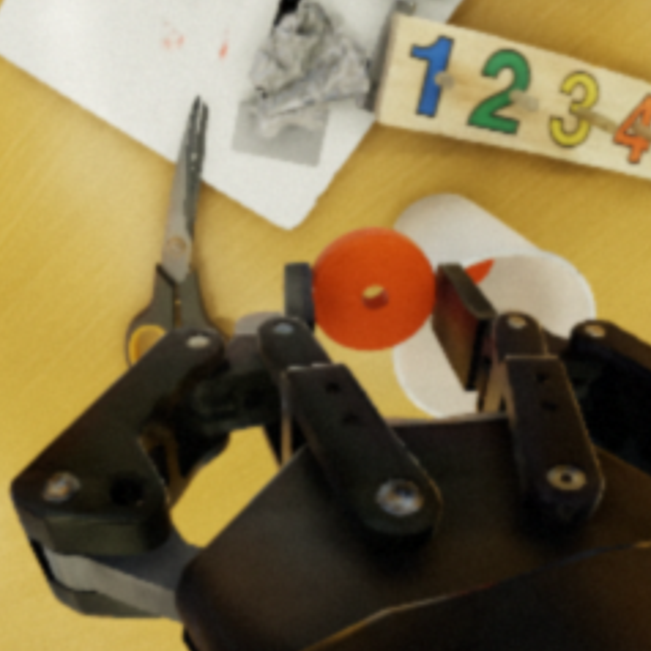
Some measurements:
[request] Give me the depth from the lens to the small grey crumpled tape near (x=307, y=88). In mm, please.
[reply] 255 mm
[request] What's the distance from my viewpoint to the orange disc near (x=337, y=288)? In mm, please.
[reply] 164 mm
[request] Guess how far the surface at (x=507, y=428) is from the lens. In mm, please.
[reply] 99 mm
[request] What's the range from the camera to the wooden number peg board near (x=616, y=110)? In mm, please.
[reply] 270 mm
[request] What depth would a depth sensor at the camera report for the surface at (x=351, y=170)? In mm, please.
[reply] 301 mm
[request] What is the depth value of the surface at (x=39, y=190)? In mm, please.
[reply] 295 mm
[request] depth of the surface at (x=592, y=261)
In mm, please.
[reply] 340 mm
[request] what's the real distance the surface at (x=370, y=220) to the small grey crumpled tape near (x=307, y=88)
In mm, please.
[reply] 87 mm
